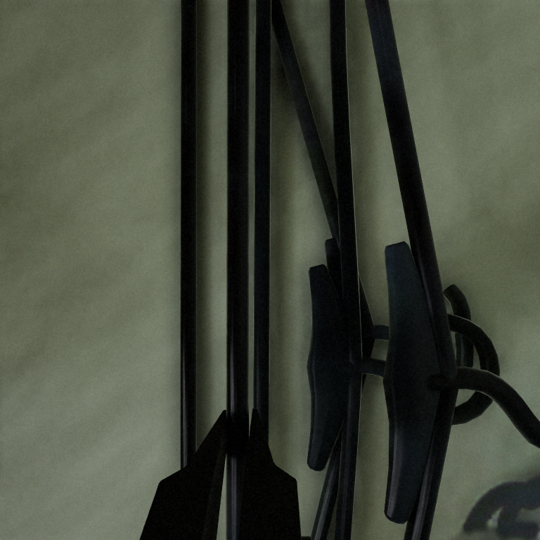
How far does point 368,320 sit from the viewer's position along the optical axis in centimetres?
15.1

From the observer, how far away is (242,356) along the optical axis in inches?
4.09

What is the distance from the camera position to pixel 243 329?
0.104m

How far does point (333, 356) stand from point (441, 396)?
0.047m

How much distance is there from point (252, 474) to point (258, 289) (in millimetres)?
75

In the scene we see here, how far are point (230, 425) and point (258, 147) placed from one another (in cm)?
11.0

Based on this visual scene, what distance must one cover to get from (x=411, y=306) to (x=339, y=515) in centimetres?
10.4

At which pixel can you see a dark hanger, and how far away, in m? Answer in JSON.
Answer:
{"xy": [422, 442], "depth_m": 0.105}

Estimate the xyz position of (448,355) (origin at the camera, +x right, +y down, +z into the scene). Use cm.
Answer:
(5.6, 2.7, 10.4)

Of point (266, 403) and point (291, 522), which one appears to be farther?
point (266, 403)

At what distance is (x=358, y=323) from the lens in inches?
5.61

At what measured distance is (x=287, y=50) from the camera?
0.150 metres

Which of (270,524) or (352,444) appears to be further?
(352,444)

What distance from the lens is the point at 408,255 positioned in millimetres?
106

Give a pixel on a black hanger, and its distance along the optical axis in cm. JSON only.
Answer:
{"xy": [328, 365], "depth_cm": 14.3}

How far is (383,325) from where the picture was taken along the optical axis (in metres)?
0.154

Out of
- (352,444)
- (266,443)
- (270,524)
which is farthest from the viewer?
(352,444)

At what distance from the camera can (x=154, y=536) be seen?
0.067 metres

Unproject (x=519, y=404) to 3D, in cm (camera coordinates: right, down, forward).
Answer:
(7.9, 4.3, 10.4)
